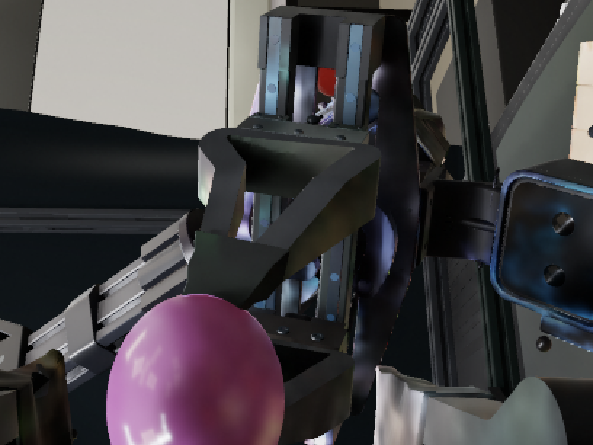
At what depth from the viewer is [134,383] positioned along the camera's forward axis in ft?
0.604

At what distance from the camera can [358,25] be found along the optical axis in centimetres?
26.2

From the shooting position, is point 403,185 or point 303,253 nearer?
point 303,253

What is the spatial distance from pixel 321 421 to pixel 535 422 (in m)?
0.172

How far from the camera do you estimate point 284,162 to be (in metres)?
0.262

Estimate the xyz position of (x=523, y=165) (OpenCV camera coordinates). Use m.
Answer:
(0.175, -0.044, 0.708)

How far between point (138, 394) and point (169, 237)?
279mm

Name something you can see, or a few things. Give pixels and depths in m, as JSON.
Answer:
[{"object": "purple egg-shaped toy", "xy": [180, 407], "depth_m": 0.175}]

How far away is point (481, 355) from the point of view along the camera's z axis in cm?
80.2

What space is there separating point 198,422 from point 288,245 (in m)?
0.062

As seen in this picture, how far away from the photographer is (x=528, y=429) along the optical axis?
0.102m

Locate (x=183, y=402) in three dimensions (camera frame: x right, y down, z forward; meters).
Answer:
(-0.022, 0.036, 0.176)

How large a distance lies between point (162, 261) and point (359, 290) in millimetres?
168

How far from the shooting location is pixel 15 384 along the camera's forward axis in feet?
0.460

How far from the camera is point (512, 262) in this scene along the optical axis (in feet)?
1.016

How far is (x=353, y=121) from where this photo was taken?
272 mm

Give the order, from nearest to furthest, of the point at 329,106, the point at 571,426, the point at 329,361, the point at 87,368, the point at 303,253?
the point at 571,426
the point at 303,253
the point at 329,361
the point at 329,106
the point at 87,368

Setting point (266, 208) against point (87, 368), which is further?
point (87, 368)
